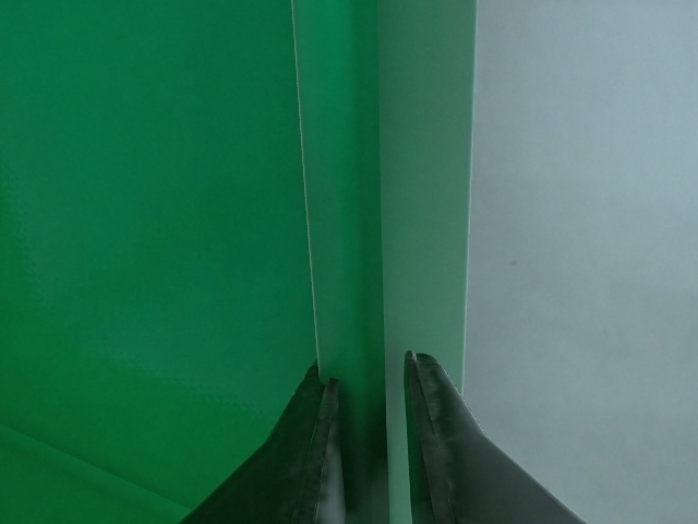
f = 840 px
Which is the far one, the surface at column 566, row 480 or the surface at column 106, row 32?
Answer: the surface at column 566, row 480
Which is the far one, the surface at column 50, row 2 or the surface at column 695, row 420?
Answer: the surface at column 695, row 420
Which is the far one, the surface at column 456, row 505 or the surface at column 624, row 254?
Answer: the surface at column 624, row 254
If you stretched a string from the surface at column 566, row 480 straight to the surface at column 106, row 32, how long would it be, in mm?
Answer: 247 mm
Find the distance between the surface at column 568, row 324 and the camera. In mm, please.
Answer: 310 mm
